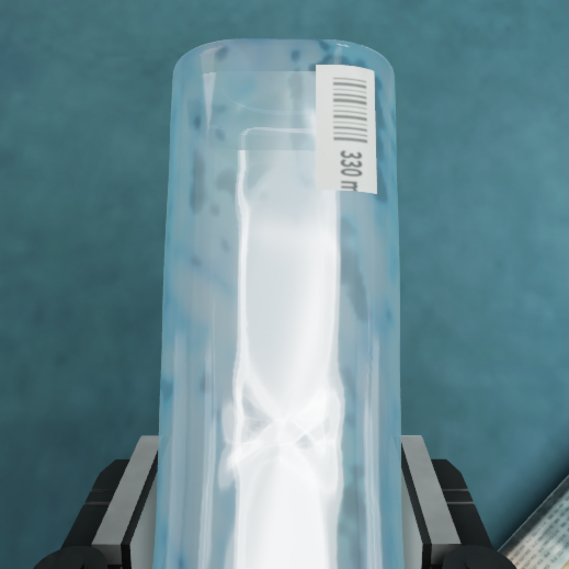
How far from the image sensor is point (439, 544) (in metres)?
0.113

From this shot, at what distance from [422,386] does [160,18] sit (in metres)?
0.180

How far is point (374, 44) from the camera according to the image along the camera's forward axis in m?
0.250

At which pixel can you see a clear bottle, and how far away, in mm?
[259,559], 116 mm

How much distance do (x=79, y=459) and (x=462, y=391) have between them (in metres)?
0.139

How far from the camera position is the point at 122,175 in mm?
245

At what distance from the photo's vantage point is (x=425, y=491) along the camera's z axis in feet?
0.415

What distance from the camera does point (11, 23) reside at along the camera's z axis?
254 millimetres

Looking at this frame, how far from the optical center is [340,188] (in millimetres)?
124

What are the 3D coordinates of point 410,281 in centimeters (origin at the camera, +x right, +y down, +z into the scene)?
(4.8, -0.2, 23.8)

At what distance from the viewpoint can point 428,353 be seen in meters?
0.235

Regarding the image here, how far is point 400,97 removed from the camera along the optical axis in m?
0.247

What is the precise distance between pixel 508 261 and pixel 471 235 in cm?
1.7

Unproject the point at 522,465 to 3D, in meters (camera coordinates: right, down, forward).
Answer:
(0.085, 0.063, 0.230)
